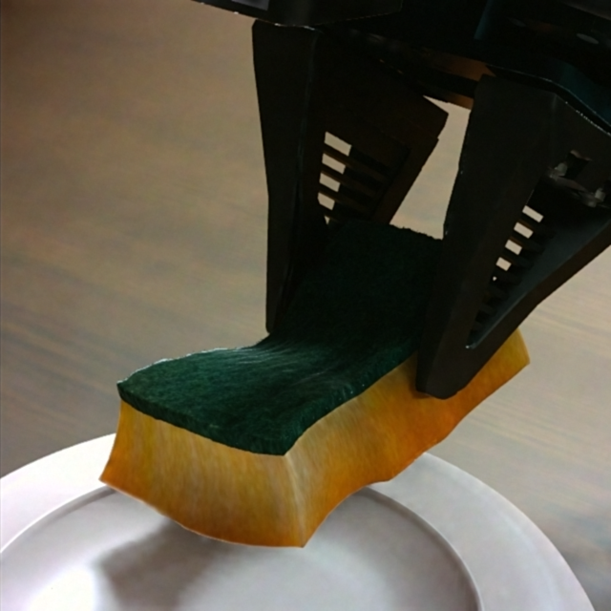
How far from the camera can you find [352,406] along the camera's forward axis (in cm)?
52.6

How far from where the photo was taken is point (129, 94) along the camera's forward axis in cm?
80.0

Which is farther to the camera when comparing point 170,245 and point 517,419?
point 170,245

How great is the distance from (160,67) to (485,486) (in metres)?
0.299

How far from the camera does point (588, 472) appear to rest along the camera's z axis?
2.019 feet

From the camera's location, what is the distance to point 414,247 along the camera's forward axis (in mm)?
563

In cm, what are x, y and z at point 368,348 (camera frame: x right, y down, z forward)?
(1.5, 1.0, 54.1)

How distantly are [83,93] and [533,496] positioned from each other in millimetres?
270

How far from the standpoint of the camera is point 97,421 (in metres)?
0.649

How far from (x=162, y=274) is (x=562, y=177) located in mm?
202

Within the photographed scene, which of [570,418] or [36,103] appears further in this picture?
[36,103]

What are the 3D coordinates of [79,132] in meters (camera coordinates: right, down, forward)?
(-0.077, -0.059, 0.782)

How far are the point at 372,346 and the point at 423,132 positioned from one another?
7.8 cm

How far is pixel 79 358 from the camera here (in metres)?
0.674

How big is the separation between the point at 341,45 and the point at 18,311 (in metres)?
0.181

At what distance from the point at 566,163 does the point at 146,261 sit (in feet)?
0.709

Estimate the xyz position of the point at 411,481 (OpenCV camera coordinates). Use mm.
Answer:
(26, 43, 563)

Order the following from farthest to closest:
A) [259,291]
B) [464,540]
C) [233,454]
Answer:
[259,291] > [464,540] > [233,454]

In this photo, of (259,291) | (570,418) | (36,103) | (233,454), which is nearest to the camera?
(233,454)

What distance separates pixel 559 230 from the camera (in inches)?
21.96

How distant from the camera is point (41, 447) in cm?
64.1

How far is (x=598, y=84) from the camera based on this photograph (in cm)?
53.0

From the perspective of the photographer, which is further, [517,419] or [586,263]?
[517,419]
